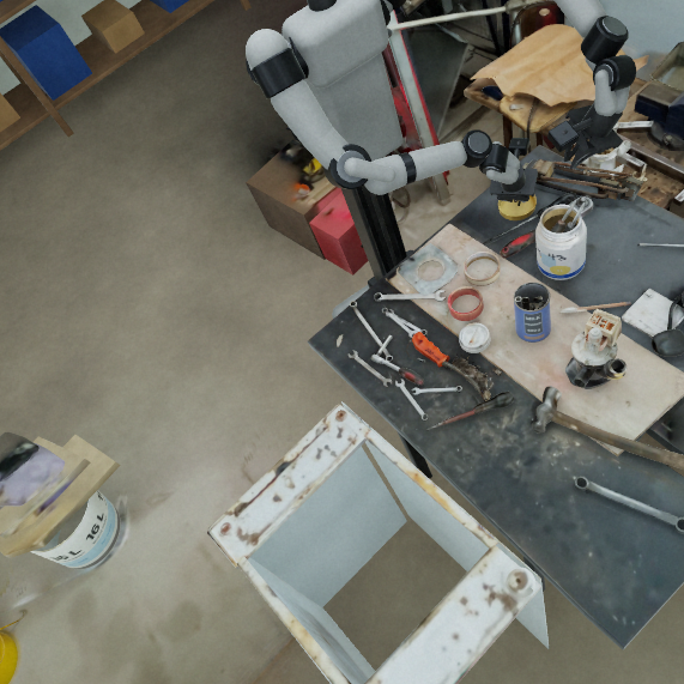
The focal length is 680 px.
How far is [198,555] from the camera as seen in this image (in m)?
2.28

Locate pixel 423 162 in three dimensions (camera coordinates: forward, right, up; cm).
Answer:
(140.1, 16.9, 37.2)

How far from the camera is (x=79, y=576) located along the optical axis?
2.36 m

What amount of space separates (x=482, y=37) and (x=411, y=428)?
7.675 ft

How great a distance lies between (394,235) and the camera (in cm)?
208.7

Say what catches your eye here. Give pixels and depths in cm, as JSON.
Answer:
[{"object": "white jar", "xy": [567, 253], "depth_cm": 143.1}]

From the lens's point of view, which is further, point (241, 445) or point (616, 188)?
point (241, 445)

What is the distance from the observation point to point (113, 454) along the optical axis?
8.516 feet

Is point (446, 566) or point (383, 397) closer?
point (383, 397)

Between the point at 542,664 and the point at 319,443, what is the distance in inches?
37.52

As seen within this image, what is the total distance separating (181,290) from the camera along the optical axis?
2.96 meters

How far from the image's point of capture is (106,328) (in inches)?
116.72

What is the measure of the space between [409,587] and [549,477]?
2.975 ft

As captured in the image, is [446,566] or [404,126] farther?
[404,126]

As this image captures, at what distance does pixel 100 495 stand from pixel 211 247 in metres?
1.23

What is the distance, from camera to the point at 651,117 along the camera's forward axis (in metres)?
1.76

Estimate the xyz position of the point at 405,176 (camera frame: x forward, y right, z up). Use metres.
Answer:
(1.398, 0.131, 0.341)

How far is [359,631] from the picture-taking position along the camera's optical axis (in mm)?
2004
